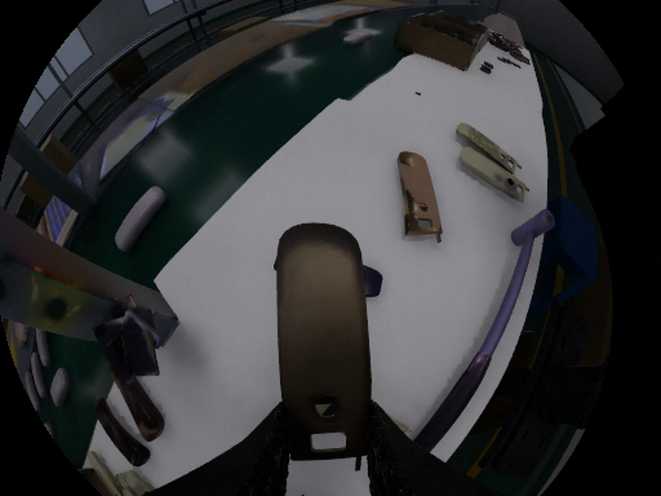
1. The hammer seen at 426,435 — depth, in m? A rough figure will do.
0.13 m.
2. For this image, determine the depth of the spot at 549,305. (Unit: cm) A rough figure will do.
68 cm.
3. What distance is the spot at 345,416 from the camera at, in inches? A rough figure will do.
3 in.
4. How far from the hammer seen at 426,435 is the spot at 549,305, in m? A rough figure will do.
1.06 m.
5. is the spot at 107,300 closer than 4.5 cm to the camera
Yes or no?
No.
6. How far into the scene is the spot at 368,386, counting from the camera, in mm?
78 mm.
